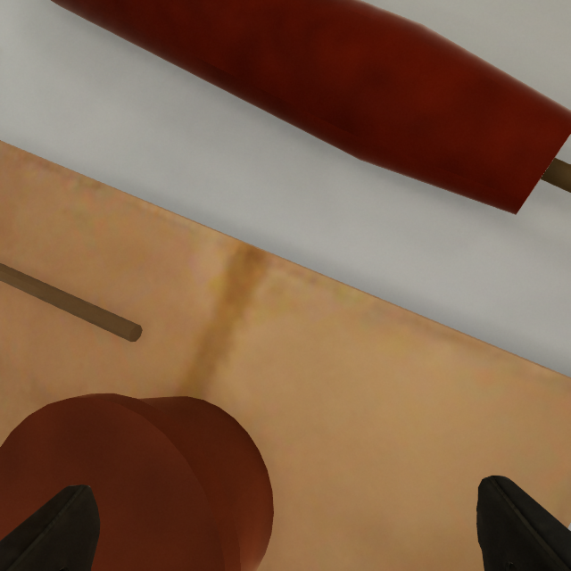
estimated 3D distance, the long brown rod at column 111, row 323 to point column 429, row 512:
0.166 meters
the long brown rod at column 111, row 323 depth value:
0.219 meters
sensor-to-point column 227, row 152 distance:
0.226 meters
